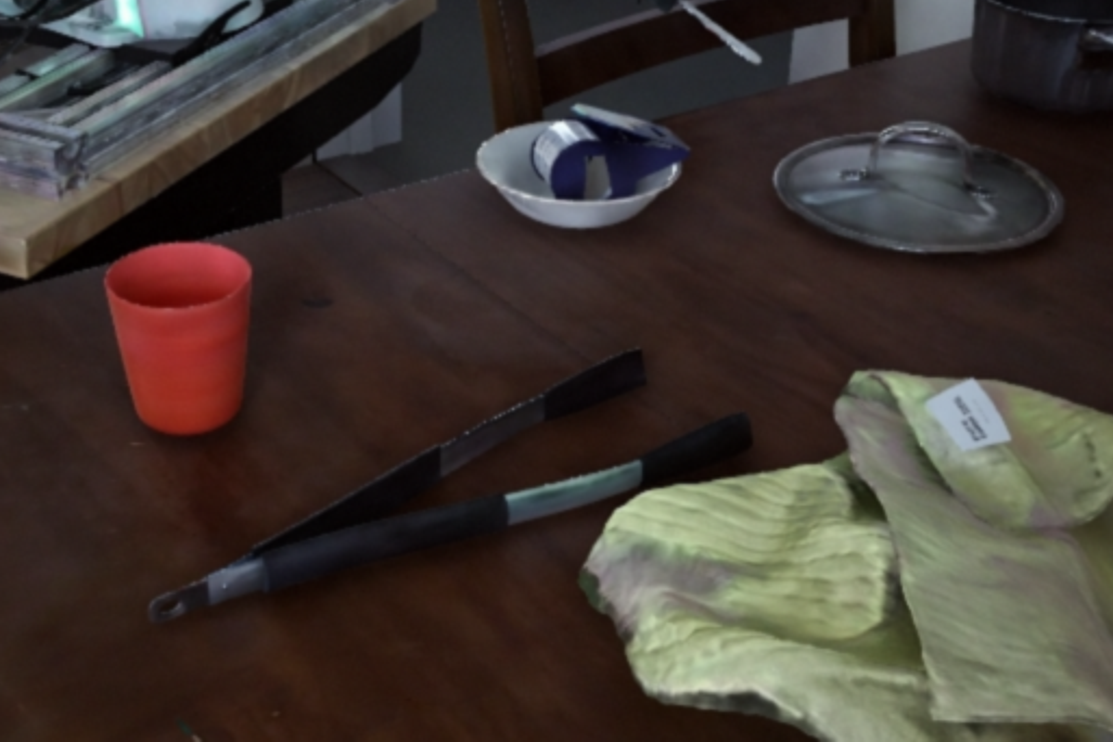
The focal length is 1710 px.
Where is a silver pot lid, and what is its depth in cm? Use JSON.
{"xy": [934, 187], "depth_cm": 116.0}
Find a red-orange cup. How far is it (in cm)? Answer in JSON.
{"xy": [202, 324], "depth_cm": 87.0}
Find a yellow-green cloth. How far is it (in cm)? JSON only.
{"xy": [853, 560], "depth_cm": 72.8}
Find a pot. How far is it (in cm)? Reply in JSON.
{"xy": [1029, 27], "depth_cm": 127.4}
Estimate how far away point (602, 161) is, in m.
1.149
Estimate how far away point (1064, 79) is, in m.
1.280
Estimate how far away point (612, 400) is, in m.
0.945
